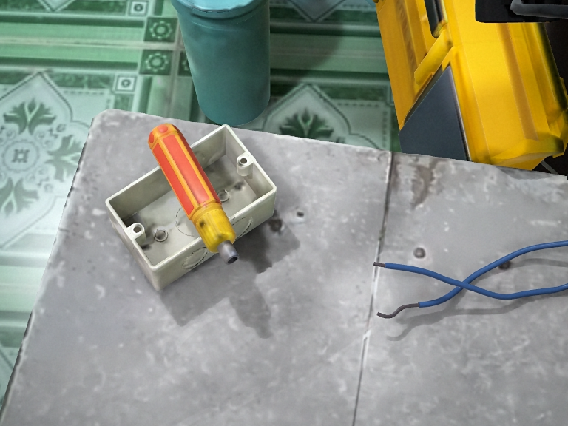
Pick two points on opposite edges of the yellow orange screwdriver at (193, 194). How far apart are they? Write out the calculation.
Actual size ≈ 2.3 cm
Endpoints: (179, 203), (211, 185)
Size in the image = sqrt((211 - 179)^2 + (203 - 185)^2) = 37 px
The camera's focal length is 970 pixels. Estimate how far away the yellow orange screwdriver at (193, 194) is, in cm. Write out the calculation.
Distance from the camera = focal length * actual size / size in the image = 970 * 2.3 / 37 = 60.3 cm
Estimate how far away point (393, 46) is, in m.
0.868
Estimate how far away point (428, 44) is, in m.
0.806
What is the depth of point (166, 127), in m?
0.636
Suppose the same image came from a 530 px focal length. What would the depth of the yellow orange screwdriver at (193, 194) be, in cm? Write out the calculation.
Distance from the camera = focal length * actual size / size in the image = 530 * 2.3 / 37 = 32.9 cm
